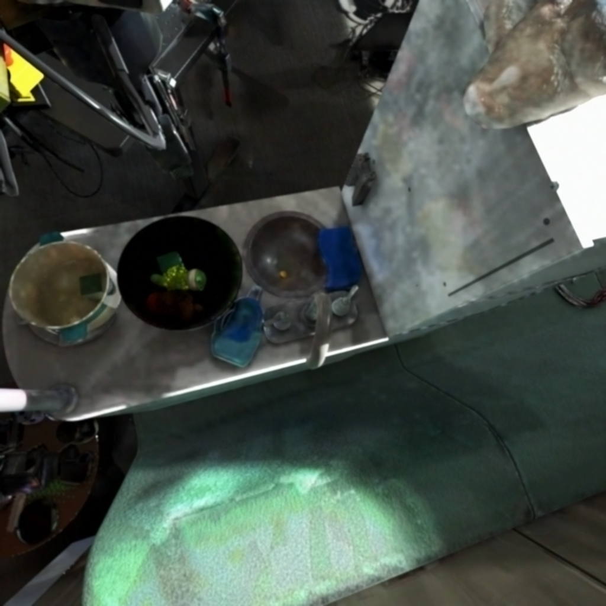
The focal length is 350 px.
How far away does the surface at (242, 542) sit from the point where this was shot (centimeters)? Number only.
56.8

What is the distance between the camera and the surface at (68, 77) (centimeters)? Number only.
76.4

What's the depth of the green plush toy at (171, 279) in this frame (centimeters)? Number only.
51.0

Could you estimate how far the brown toy at (176, 305) is from the camera (centimeters)? Number only.
50.8

